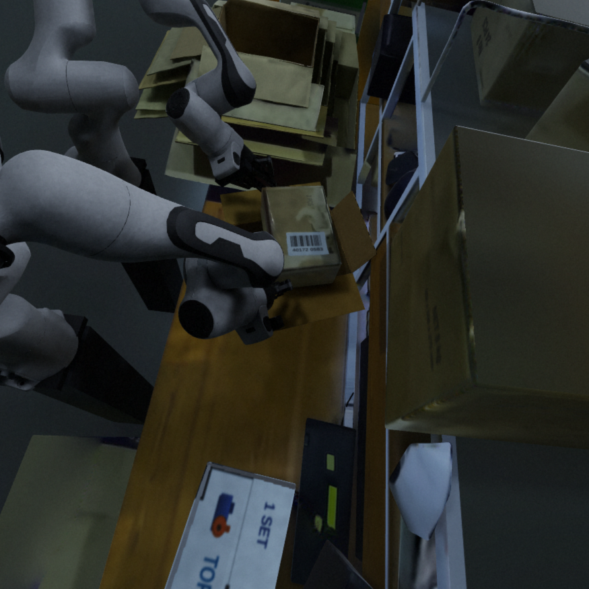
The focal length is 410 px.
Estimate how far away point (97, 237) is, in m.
0.485
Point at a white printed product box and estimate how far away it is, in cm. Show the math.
Location: (238, 525)
Endpoints: (185, 524), (282, 549)
Apparent span = sqrt((282 - 185)**2 + (549 - 524)**2) = 100 px
True span ~ 19.2 cm
Distance = focal length * true span / apparent span = 410 * 19.2 / 100 = 78.7 cm
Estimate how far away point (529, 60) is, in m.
0.827
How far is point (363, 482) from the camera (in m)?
1.037
